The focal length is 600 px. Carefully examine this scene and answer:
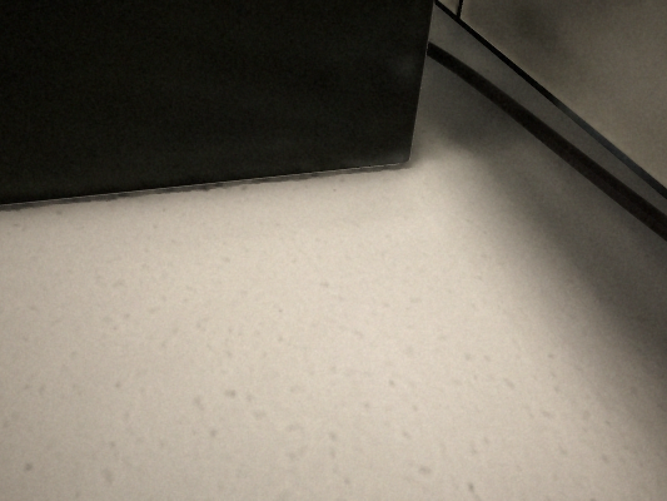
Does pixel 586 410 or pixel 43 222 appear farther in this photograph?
pixel 43 222

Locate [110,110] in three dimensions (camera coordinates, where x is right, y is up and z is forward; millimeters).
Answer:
(-64, 40, 171)

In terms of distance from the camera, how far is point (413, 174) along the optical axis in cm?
21.0

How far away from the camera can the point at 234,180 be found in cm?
19.9

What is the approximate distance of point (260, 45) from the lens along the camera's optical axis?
0.555ft

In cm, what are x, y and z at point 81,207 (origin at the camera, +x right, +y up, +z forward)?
(-8.0, 1.4, 18.8)

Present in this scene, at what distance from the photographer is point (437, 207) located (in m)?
0.197

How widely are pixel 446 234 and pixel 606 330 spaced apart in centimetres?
5.2

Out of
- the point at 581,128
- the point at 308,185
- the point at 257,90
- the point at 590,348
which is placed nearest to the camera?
the point at 590,348

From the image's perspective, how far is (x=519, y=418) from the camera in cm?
13.8

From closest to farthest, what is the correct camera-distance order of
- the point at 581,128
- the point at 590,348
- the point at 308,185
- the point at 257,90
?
the point at 590,348
the point at 257,90
the point at 308,185
the point at 581,128

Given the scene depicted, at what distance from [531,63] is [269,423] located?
0.203m

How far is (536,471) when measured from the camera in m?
0.129

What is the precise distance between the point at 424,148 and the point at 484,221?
45mm

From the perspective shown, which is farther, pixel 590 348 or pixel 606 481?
pixel 590 348

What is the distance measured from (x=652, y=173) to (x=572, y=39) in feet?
0.210

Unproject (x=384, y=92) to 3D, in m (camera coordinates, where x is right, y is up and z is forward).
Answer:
(0.016, 0.050, 0.189)

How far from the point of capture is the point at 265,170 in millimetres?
197

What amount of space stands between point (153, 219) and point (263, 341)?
6.1 cm

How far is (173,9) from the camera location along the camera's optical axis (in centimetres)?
15.7

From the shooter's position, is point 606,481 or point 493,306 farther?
point 493,306

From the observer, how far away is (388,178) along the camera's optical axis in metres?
0.208

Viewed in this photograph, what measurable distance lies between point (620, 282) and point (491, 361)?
0.053 meters
